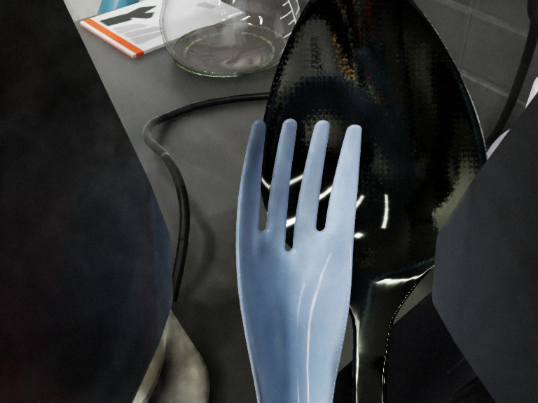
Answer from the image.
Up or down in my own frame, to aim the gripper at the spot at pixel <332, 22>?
Up
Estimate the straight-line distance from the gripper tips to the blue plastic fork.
About 0.046 m
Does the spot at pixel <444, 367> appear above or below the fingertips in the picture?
Below
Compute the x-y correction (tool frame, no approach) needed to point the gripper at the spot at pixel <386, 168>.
Right by 0.024 m, up by 0.001 m
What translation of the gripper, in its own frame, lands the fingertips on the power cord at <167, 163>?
Left by 0.069 m, down by 0.052 m, forward by 0.293 m
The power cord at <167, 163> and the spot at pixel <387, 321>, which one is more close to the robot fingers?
The spot at pixel <387, 321>
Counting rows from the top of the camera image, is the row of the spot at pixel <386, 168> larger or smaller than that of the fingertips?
Smaller
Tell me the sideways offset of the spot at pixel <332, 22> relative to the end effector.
Right by 0.010 m
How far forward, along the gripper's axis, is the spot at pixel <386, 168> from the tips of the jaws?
About 0.062 m
